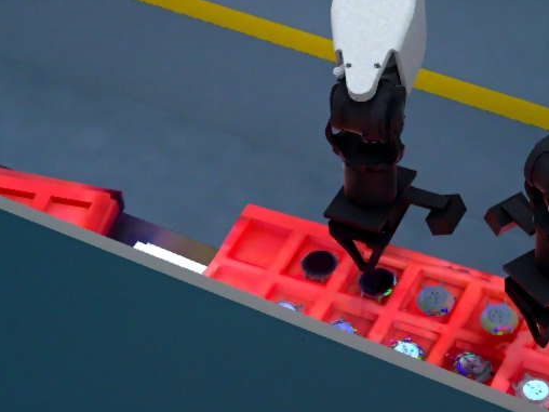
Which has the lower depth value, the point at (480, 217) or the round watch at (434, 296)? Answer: the round watch at (434, 296)
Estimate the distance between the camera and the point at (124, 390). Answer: 1.39m
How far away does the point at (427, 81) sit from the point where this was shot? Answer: 3.62m
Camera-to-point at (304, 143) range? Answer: 3.51m
